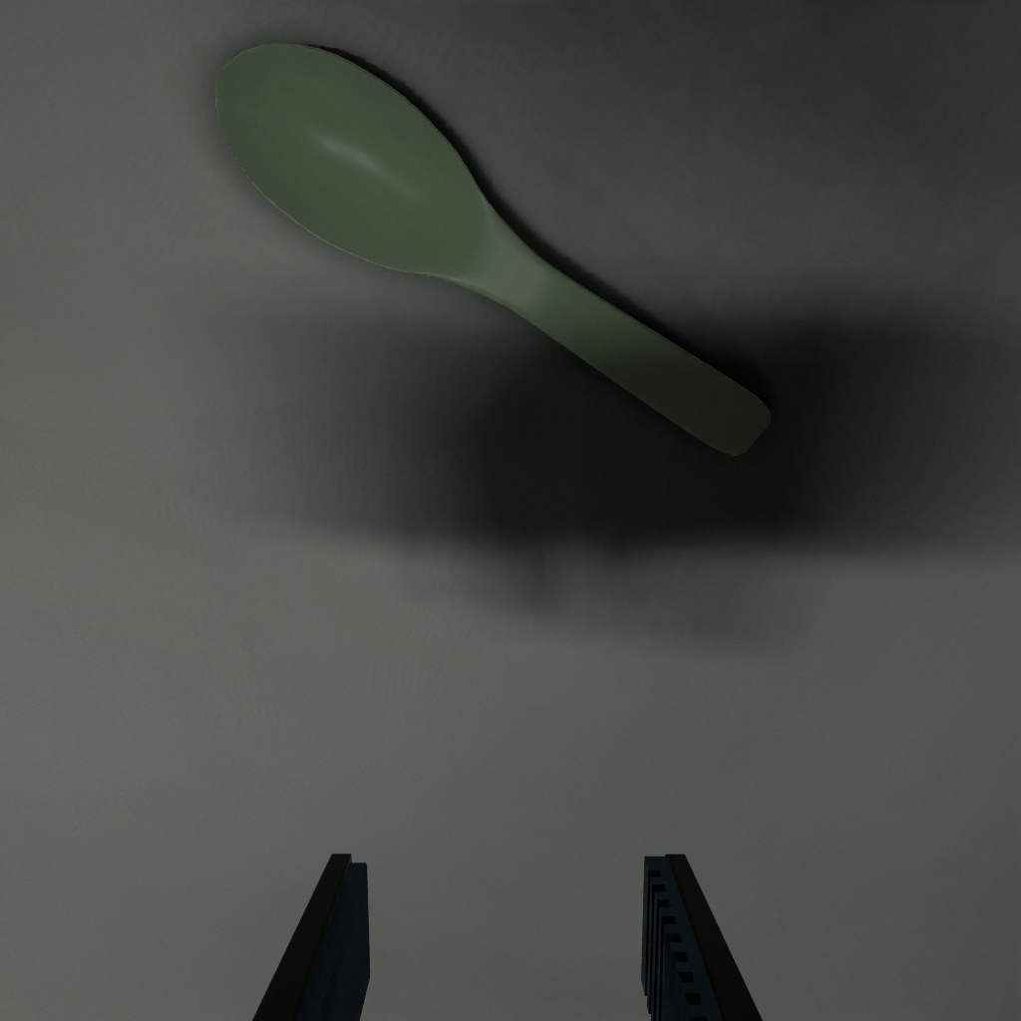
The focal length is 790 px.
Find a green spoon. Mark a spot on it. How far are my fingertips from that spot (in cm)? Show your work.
Where the fingertips would meet: pixel (508, 919), depth ≈ 14.0 cm
Green spoon: pixel (315, 116), depth ≈ 17.4 cm
Forward = object depth - fingertip depth = 17.4 - 14.0 = 3.4 cm
Right of the fingertips ≈ -4.3 cm
Down from the fingertips ≈ -16.0 cm
Total distance = √(forward² + right² + down²) = √(3.4² + (-4.3)² + (-16.0)²) = 16.9 cm
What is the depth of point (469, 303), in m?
0.200
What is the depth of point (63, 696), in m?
0.272
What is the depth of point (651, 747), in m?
0.281
